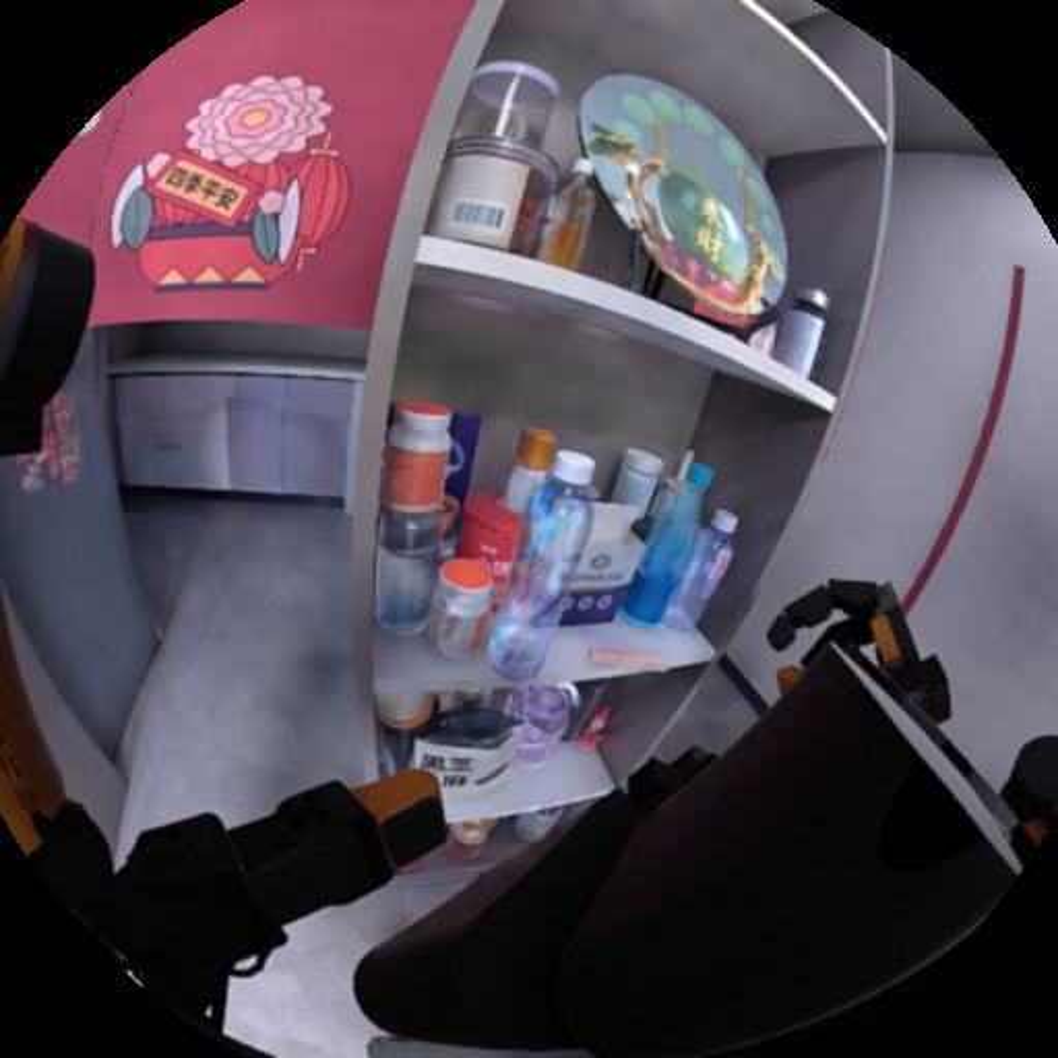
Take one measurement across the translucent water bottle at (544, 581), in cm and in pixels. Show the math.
True size ≈ 5.5 cm
Edge pixels: (508, 572), (569, 588)
Apparent size = √((569 − 508)² + (588 − 572)²) = 63 px
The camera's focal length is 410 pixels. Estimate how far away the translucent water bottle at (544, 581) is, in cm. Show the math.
Distance from the camera = focal length × true size ÷ apparent size = 410 × 5.5 ÷ 63 = 35.8 cm
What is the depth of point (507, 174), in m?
0.198
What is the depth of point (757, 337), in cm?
40.3
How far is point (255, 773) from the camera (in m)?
0.866
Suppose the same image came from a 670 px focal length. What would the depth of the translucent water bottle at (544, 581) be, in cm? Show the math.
Distance from the camera = focal length × true size ÷ apparent size = 670 × 5.5 ÷ 63 = 58.5 cm
